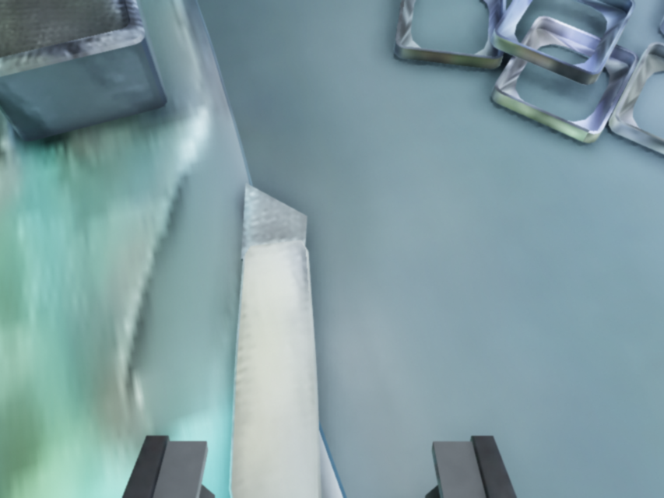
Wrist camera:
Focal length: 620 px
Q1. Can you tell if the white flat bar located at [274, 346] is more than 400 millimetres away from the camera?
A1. no

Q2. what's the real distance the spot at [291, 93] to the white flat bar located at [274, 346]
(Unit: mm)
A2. 102 millimetres

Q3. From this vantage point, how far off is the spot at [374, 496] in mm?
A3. 169 millimetres

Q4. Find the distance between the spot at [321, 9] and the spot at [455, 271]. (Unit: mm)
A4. 124 millimetres

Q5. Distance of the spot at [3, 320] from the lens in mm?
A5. 187 millimetres

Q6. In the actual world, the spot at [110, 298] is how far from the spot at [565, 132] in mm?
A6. 165 millimetres

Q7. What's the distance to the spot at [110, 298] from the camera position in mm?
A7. 191 millimetres

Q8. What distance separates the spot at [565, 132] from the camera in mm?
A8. 222 millimetres

